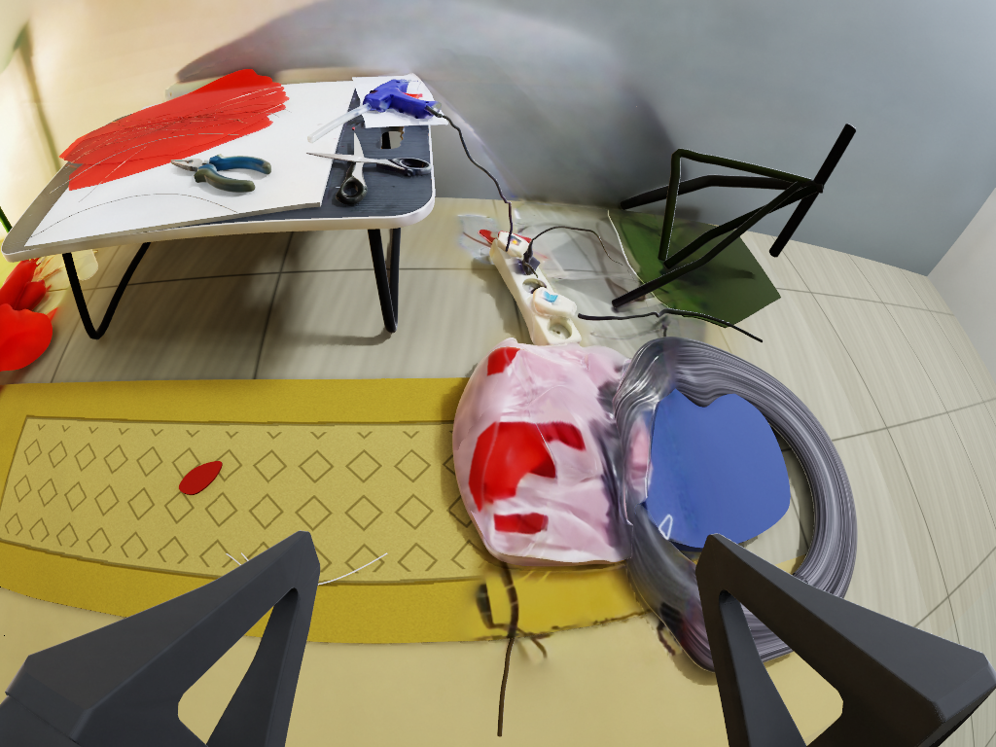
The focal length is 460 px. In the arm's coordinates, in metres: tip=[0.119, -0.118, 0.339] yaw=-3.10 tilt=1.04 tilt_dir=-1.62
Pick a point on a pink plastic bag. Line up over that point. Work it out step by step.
Pink plastic bag: pixel (551, 432)
Where the gripper would land: (438, 640)
Offset right in the image ≈ 0.113 m
Offset up in the image ≈ 0.230 m
Image right, in the arm's axes = (cos(yaw), sin(yaw)) = (cos(-3.10), sin(-3.10)) = (-0.999, -0.042)
Image up, in the arm's axes = (-sin(yaw), cos(yaw)) = (0.042, -0.999)
Move = offset right × image right + offset up × image up = 0.113 × (-0.999, -0.042) + 0.230 × (0.042, -0.999) = (-0.103, -0.235) m
Goal = tip + move = (0.119, -0.118) + (-0.103, -0.235) = (0.016, -0.353) m
Distance to move = √((-0.103)² + (-0.235)²) = 0.257 m
Lined up already (within 0.02 m)? 0.257 ≥ 0.02, so no
